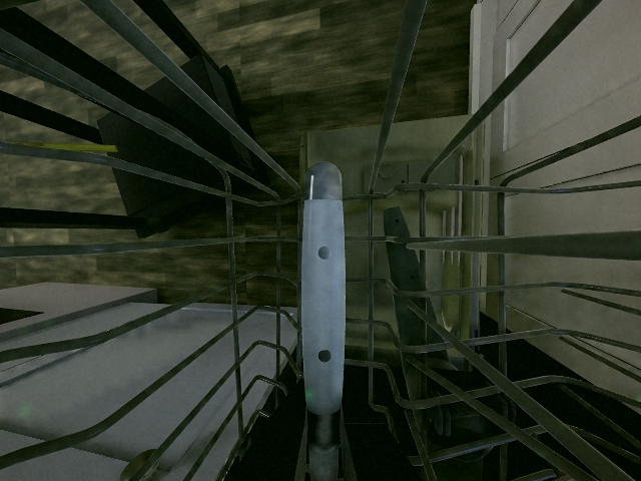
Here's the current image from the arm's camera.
> Which is farther out, the spot at pixel (61, 57) or the spot at pixel (478, 147)?
It's the spot at pixel (478, 147).
> Seen from the camera, which is farther off, the spot at pixel (291, 397) or the spot at pixel (560, 101)?
I'd go with the spot at pixel (560, 101).
> Between the spot at pixel (210, 427) and the spot at pixel (98, 365), which is at greater depth?
That would be the spot at pixel (98, 365).
> Can you tell how far the spot at pixel (181, 452) is from the camera? A rough figure will do.
It's about 25 cm away.
> From the spot at pixel (61, 57), how far is the spot at pixel (181, 452)? A rough figure will do.
About 52 cm.
